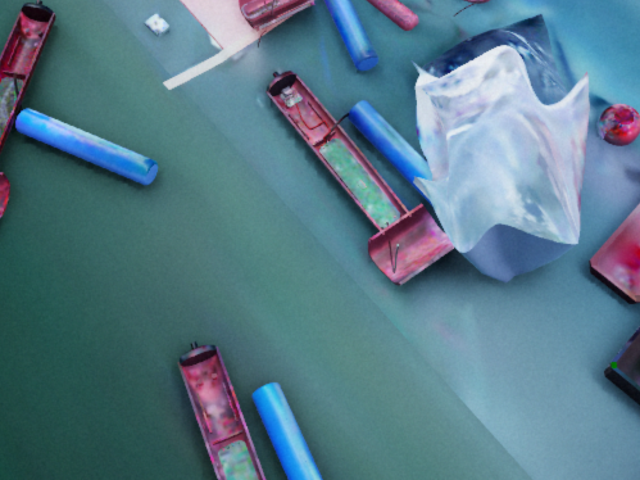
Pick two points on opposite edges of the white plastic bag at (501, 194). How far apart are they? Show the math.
Real span ≈ 20.3 cm
Edge pixels: (500, 46), (502, 282)
Span in the image = √((502 - 500)² + (282 - 46)²) = 236 px
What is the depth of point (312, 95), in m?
0.82
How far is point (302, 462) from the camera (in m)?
0.68
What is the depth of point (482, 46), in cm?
83.8
